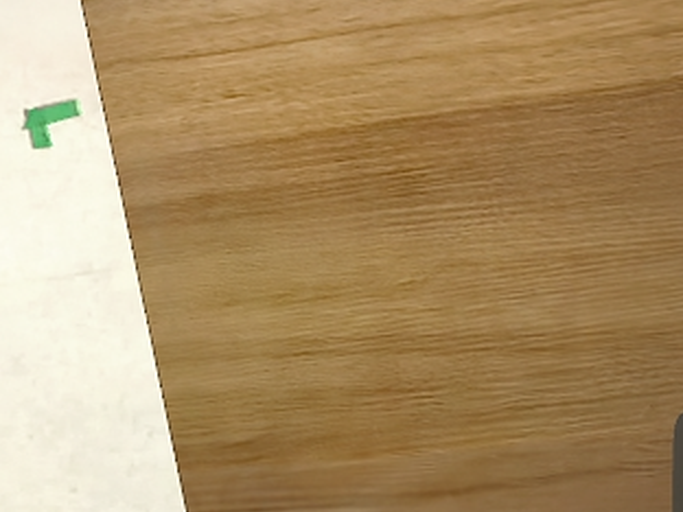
> Depth comparison between the spot at pixel (679, 510) and the spot at pixel (294, 309): which is farther?
The spot at pixel (294, 309)
> What is the distance between the camera and the spot at pixel (581, 427)?
About 543 millimetres
> Along the viewing direction, how far away is the spot at pixel (467, 489)?
About 560 millimetres
> Can you tell how far the spot at pixel (543, 22) is from the camera?
About 493 millimetres
> How far does the camera sit from the spot at pixel (467, 18)?
About 496 millimetres
> Where along the depth axis is the spot at pixel (561, 14), counting from the camera?
About 491 millimetres
